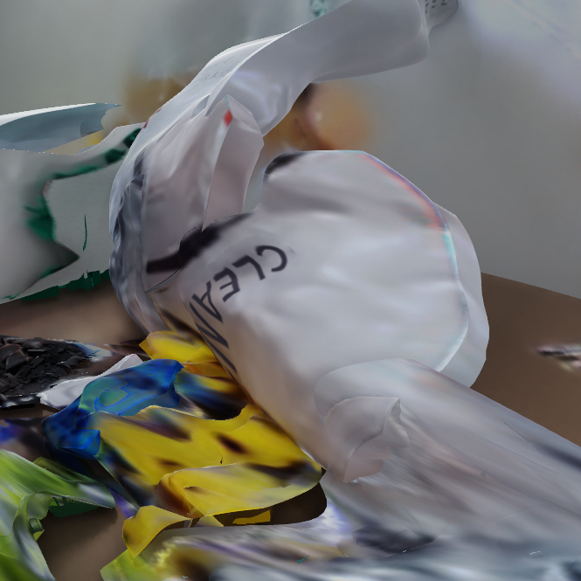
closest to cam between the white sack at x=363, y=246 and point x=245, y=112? white sack at x=363, y=246
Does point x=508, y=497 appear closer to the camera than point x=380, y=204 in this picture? Yes.
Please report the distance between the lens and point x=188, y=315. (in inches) 14.1
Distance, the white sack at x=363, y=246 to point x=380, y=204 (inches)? 1.5
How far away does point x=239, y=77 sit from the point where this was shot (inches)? 13.1
